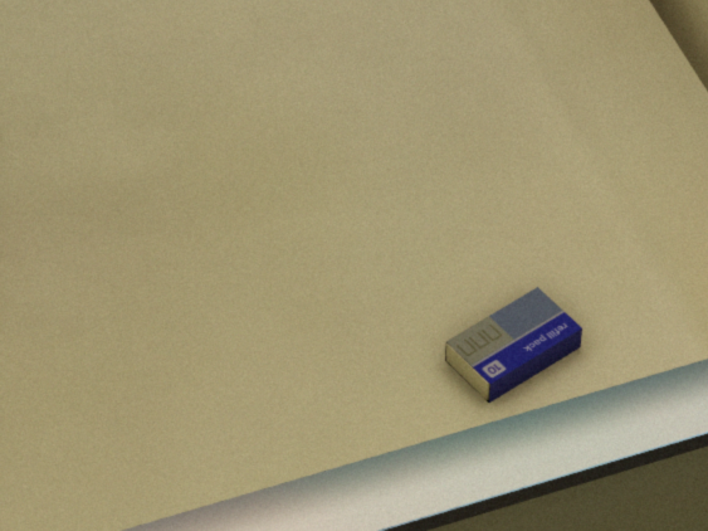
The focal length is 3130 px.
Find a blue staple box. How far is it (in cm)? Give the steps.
Location: (518, 336)
Edges: (499, 310), (537, 373)
Span in pixels = √((537 - 499)² + (373 - 310)²) = 74 px
True span ≈ 3.4 cm
Depth = focal length · true span / span in pixels = 3130 · 3.4 / 74 = 143.8 cm
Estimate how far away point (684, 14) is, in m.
1.564
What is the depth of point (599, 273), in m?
1.476
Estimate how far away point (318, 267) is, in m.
1.475
